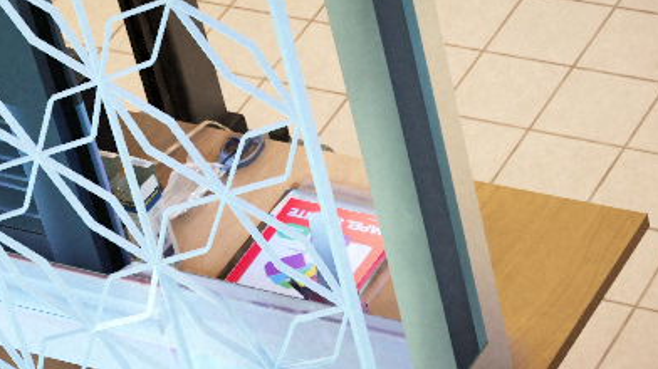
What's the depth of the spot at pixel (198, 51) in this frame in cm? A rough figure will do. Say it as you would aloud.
five hundred sixty-two centimetres

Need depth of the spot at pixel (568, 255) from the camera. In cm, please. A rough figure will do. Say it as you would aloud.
four hundred forty-one centimetres

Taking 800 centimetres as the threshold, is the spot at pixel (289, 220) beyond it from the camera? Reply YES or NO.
NO

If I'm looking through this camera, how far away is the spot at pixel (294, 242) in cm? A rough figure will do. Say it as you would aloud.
four hundred fifty-three centimetres

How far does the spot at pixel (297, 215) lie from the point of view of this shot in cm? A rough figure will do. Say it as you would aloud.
four hundred fifty-eight centimetres

